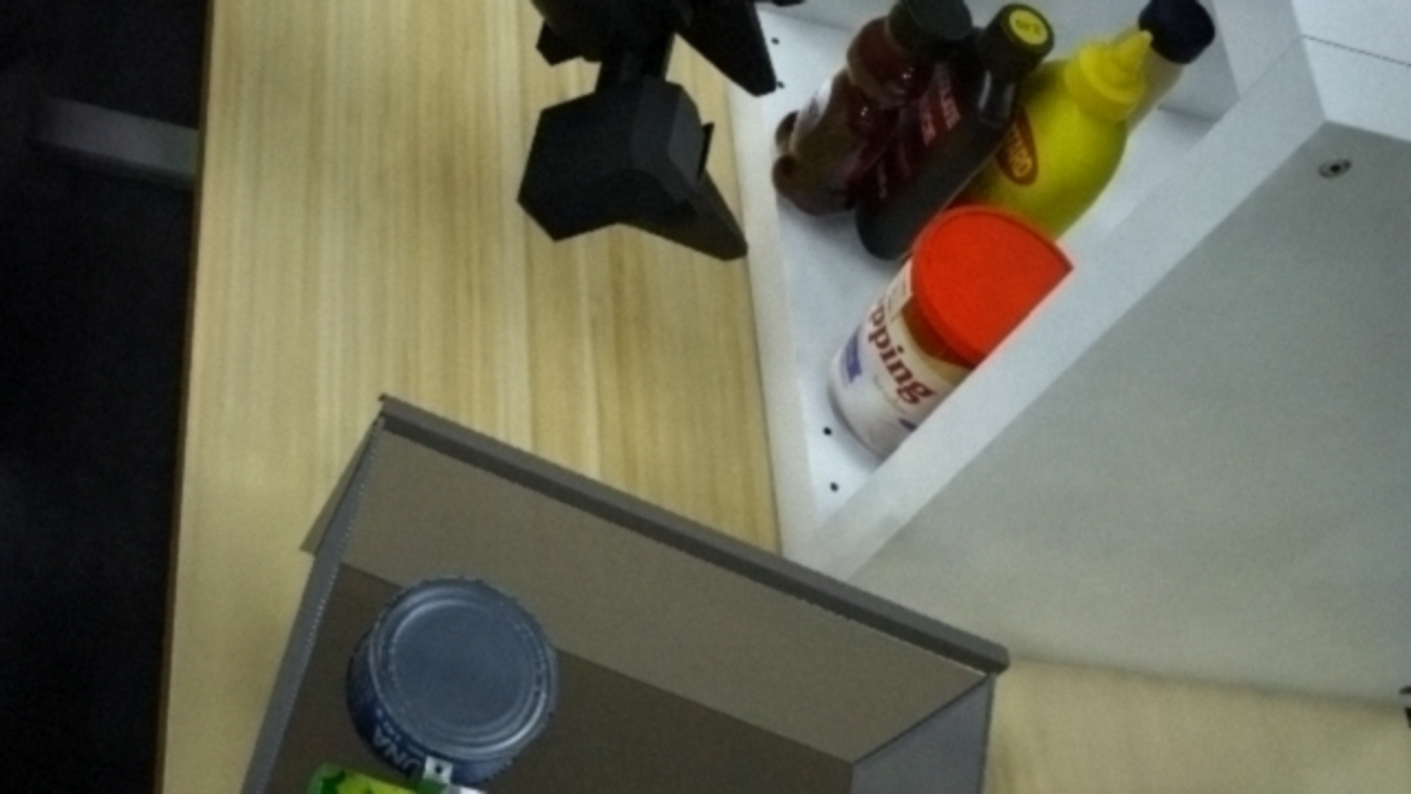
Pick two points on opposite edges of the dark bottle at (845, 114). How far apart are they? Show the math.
Physical size ≈ 4.8 cm
Edge pixels: (811, 92), (888, 141)
Size in the image = √((888 − 811)² + (141 − 92)²) = 91 px
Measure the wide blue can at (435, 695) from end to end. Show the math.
Physical size ≈ 9.2 cm
Edge pixels: (374, 757), (525, 606)
Size in the image = √((525 − 374)² + (757 − 606)²) = 214 px
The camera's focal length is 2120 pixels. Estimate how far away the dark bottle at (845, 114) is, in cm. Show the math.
Depth = focal length × physical size / size in the image = 2120 × 4.8 / 91 = 111.8 cm
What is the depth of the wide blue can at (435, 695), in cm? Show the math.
Depth = focal length × physical size / size in the image = 2120 × 9.2 / 214 = 91.1 cm
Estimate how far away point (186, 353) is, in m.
0.987
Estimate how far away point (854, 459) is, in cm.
105.8
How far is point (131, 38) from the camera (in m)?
2.142
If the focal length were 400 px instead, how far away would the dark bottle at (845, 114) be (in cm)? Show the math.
Depth = focal length × physical size / size in the image = 400 × 4.8 / 91 = 21.1 cm
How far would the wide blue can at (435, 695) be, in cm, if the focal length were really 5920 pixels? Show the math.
Depth = focal length × physical size / size in the image = 5920 × 9.2 / 214 = 254.5 cm
